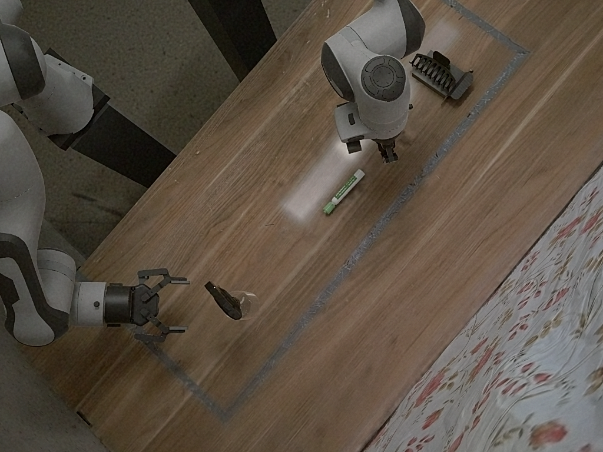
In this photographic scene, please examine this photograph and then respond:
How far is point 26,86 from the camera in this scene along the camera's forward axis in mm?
798

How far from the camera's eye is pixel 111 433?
126.5cm

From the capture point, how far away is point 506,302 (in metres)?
1.058

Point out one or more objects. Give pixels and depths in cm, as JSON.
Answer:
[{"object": "black clip", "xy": [445, 63], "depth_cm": 122.8}, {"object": "black spray cap", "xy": [233, 303], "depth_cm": 110.4}]

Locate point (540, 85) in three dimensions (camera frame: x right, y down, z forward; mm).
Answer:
(521, -306, 1240)

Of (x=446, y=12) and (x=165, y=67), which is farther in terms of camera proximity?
(x=165, y=67)

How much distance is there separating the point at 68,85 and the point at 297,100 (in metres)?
0.521

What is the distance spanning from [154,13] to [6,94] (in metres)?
1.767

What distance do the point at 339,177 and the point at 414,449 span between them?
618mm

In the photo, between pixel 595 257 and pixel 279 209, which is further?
pixel 279 209

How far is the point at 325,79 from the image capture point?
4.316 feet

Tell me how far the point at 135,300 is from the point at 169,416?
0.301 meters

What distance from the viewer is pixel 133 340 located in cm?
128.9

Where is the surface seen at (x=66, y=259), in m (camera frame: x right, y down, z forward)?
(-0.428, 0.062, 1.033)

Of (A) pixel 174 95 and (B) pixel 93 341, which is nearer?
(B) pixel 93 341

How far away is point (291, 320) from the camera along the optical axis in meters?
1.243

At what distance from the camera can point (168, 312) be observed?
1.287 metres

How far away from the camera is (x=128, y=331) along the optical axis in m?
1.295
